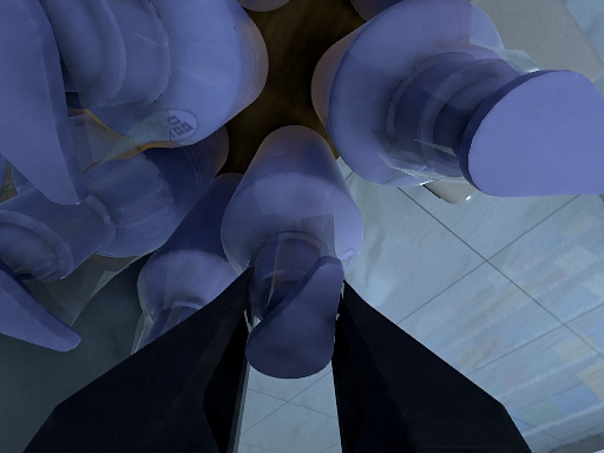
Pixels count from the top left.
By how much does the camera's distance to pixel (461,289) exceed its distance to pixel (328,313) (mm)? Just the number.

1202

By how much does the camera's distance to pixel (319,385) exceed its distance to the purple pump bottle @ (306,258) (mm)? Just the number.

1635

By how much does the camera's distance to pixel (428,293) exceed its distance to pixel (464,435) (mm)? Just the number.

1245

